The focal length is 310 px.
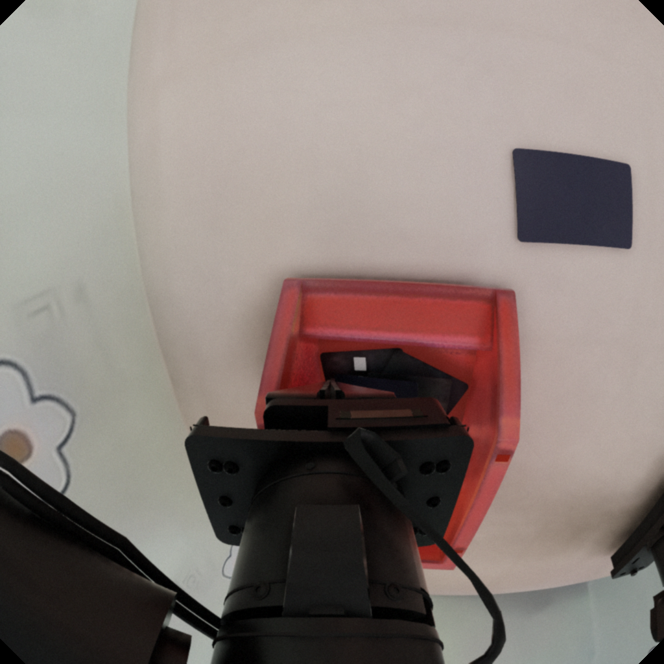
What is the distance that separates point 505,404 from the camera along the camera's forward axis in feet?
0.40

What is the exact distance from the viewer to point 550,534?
22.9 centimetres

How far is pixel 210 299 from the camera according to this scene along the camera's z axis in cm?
21.8

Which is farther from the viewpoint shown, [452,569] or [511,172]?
[452,569]

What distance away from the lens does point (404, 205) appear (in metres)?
0.16

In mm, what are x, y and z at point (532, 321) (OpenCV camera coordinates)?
(124, -7, 165)

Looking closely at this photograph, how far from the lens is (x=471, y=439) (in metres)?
0.10

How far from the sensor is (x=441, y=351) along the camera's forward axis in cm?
18.5

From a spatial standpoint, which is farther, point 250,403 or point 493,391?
point 250,403

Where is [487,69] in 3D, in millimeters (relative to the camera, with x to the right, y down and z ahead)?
(87, -148, 116)

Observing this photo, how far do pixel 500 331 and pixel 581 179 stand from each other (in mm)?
108

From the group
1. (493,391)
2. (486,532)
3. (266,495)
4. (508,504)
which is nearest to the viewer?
(266,495)

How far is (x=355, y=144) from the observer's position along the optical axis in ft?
0.51

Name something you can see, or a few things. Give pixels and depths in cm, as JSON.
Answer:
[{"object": "dark navy card", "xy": [554, 207], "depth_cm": 13.5}]

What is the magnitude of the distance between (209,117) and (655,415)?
0.42 metres

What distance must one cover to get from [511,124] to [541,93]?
1.27 inches

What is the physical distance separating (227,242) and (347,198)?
86 mm

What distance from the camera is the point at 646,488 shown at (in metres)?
0.18
